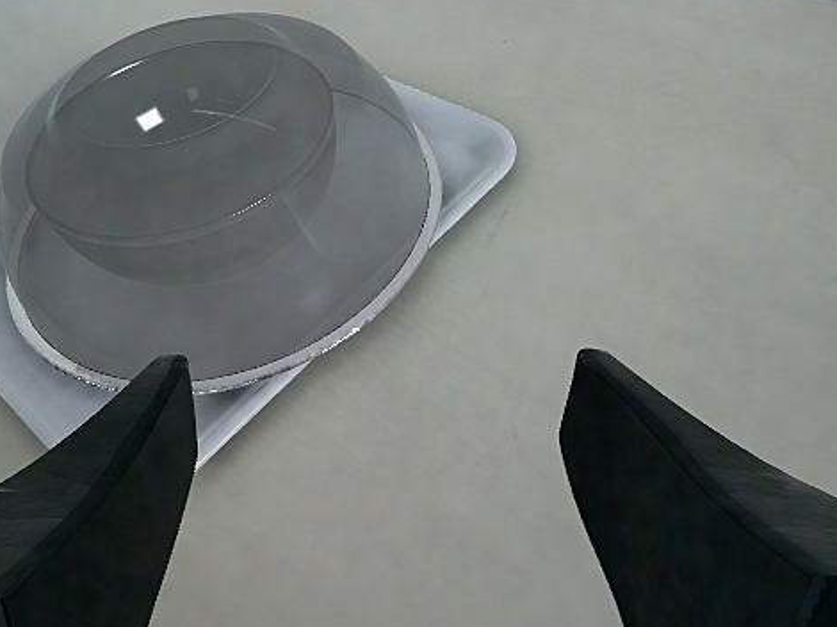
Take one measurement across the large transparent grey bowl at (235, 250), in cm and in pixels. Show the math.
Physical span ~ 19.1 cm
Edges: (0, 255), (432, 147)
Apparent span = sqrt((432 - 0)**2 + (255 - 147)**2) = 445 px
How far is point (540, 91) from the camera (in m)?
0.413
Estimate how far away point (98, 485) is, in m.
0.084
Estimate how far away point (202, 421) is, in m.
0.290
